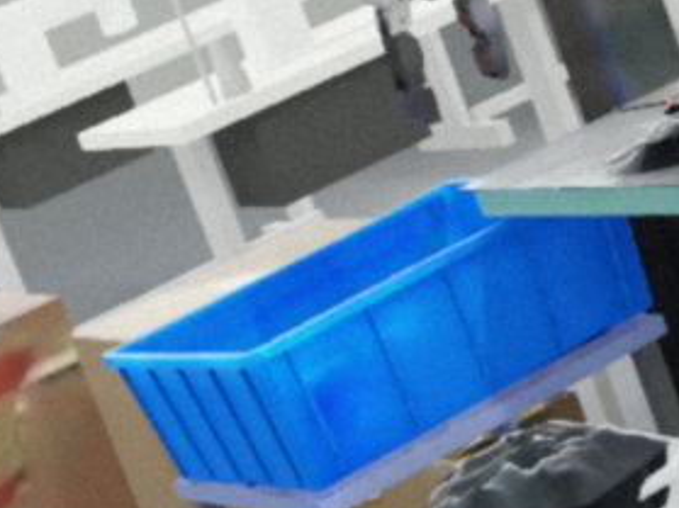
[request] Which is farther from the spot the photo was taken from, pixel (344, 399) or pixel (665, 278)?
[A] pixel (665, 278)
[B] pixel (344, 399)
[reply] [A]
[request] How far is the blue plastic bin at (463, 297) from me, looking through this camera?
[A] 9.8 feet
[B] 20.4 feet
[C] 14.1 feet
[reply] [A]
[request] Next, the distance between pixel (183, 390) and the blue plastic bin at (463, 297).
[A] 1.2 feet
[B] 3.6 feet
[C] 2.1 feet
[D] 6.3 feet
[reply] [A]
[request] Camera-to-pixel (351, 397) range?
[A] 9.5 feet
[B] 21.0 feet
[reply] [A]
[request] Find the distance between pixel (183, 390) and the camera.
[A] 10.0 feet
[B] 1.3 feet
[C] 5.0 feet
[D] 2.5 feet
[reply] [A]
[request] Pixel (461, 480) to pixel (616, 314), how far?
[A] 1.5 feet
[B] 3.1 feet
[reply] [A]
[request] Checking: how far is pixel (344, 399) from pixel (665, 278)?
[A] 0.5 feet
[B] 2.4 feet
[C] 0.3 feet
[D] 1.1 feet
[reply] [B]
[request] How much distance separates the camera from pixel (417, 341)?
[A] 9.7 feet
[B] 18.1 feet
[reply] [A]
